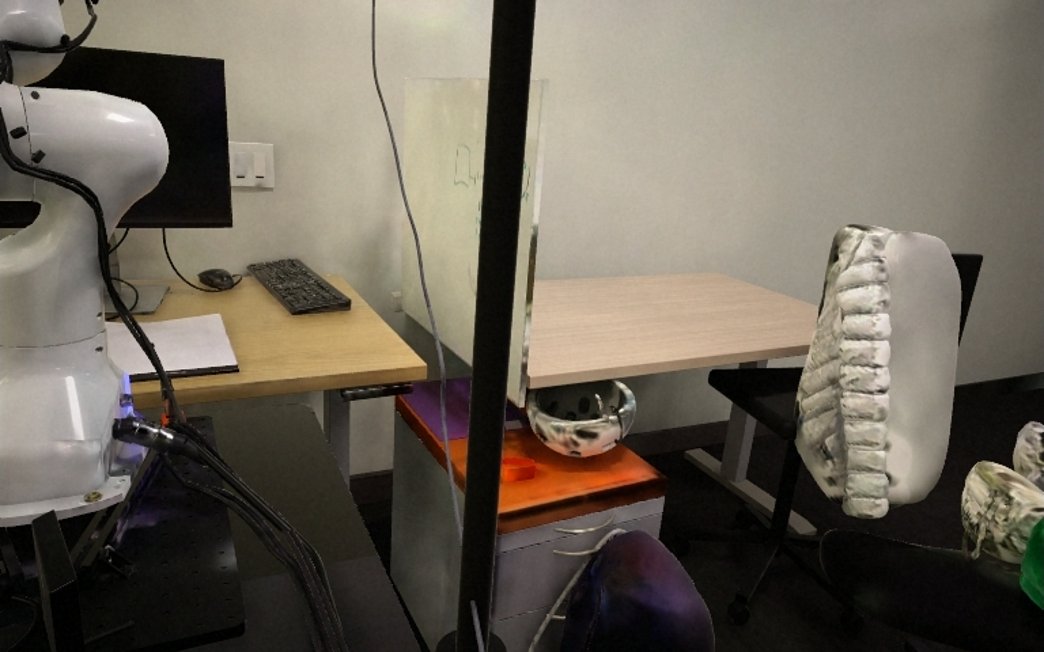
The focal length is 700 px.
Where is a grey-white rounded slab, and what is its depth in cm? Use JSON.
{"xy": [878, 436], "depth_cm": 138.4}
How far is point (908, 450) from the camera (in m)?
1.499
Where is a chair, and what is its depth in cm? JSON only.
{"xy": [771, 402], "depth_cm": 178.3}
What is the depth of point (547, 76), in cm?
209.6
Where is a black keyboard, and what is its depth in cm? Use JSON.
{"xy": [290, 279], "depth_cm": 172.9}
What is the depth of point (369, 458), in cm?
222.2
